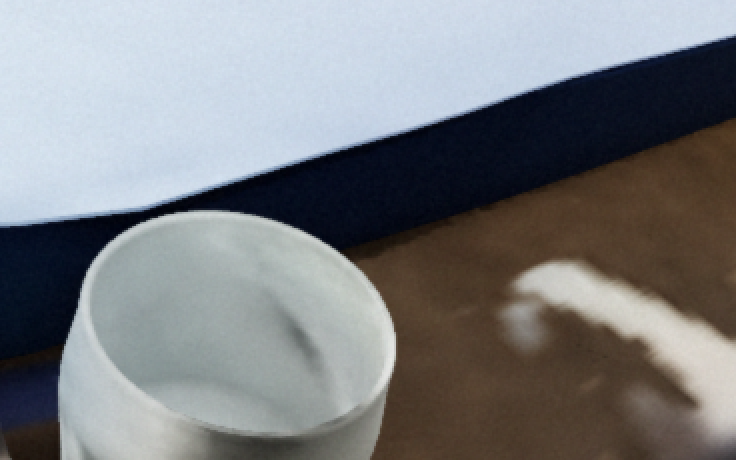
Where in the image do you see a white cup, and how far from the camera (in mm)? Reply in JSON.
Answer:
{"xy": [207, 335], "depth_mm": 275}

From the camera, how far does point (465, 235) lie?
388 mm

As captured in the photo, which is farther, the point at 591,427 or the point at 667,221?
the point at 667,221

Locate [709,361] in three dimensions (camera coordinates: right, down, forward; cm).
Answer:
(12.7, 4.9, 37.0)

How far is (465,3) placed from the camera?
402 millimetres

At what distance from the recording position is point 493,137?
37.2 centimetres

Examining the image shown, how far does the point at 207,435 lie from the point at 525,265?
210mm

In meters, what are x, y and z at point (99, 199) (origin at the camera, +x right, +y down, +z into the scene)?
(-0.067, -0.007, 0.251)

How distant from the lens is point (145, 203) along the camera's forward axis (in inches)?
10.03

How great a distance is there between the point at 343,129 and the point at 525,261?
112 mm

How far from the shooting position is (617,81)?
40.8 cm

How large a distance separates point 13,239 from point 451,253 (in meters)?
0.174

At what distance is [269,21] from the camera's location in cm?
34.6

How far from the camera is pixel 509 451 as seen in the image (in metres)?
0.306

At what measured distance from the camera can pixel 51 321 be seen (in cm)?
27.6

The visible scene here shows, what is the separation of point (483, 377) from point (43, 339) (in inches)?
5.50
